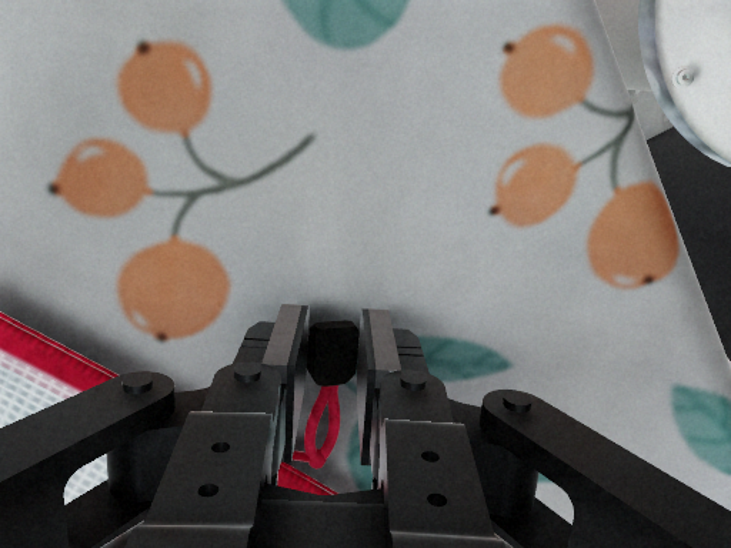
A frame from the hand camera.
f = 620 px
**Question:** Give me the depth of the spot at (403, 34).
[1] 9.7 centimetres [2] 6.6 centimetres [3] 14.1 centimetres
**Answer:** 3

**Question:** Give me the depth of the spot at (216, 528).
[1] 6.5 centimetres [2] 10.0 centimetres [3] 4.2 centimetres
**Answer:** 1

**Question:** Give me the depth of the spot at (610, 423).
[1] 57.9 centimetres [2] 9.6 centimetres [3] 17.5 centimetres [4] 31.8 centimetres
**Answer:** 3

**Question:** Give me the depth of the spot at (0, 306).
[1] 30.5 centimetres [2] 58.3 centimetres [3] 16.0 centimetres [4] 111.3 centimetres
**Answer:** 3

